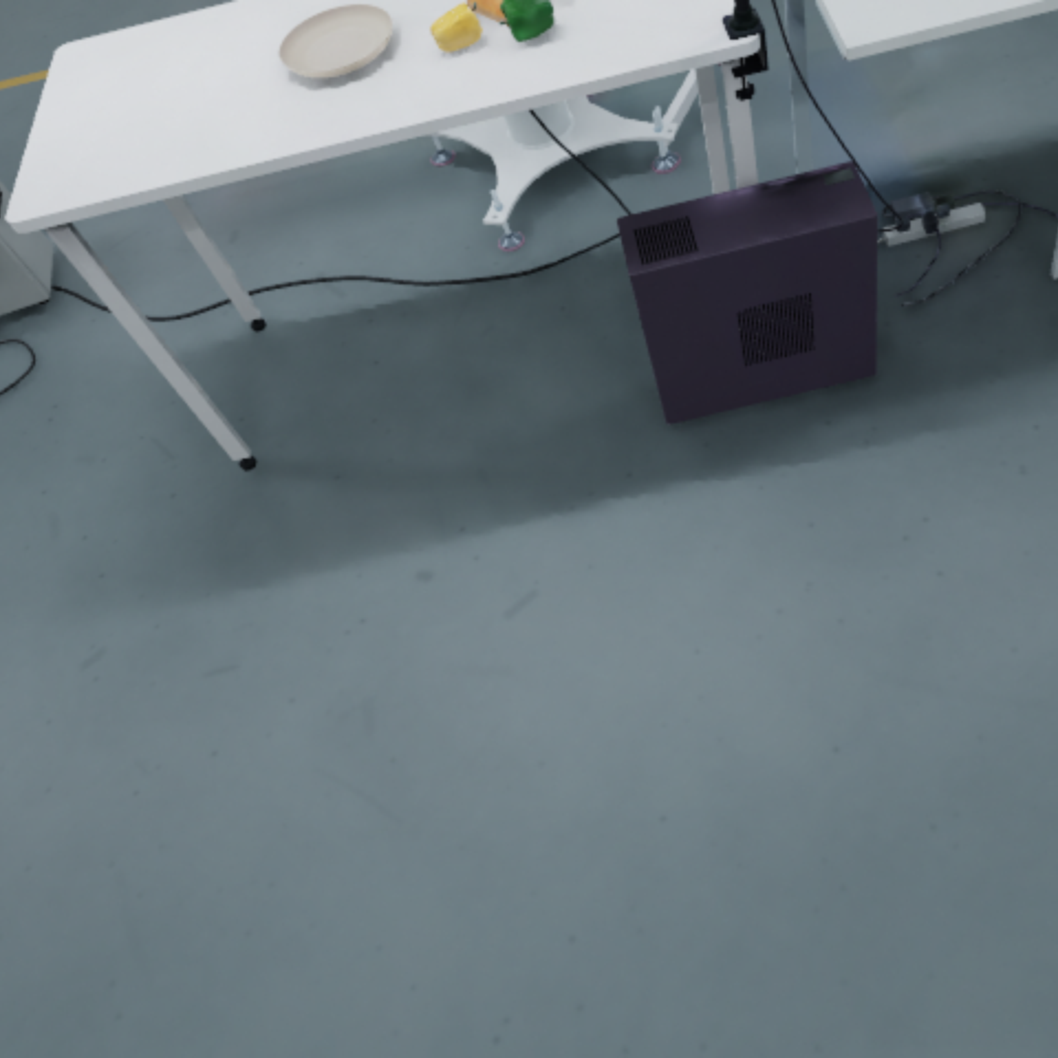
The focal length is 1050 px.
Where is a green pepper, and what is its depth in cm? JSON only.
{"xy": [527, 16], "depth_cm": 192.1}
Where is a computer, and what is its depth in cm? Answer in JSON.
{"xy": [713, 338], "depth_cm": 223.5}
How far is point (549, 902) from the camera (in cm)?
187.6
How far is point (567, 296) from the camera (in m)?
2.747
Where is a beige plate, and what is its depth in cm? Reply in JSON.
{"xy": [364, 34], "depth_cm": 205.8}
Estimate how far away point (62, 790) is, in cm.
214.9
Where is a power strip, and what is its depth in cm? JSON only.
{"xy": [975, 212], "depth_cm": 265.6}
